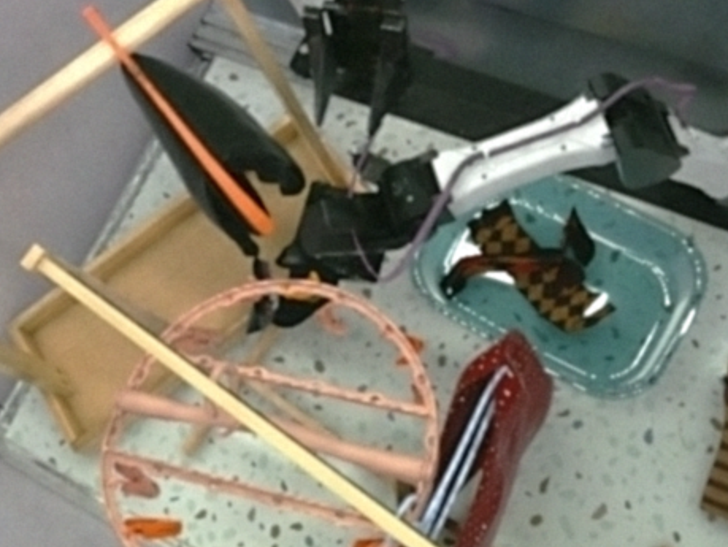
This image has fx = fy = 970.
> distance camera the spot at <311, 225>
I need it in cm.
106.9
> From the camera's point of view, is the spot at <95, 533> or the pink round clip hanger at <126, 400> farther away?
spot at <95, 533>
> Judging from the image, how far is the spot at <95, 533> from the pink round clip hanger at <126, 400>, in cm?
38.2
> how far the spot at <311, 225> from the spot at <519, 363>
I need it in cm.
26.6
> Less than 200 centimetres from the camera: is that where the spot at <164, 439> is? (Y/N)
Y.
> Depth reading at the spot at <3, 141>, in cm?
95.4
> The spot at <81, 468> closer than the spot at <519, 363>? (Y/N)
N.
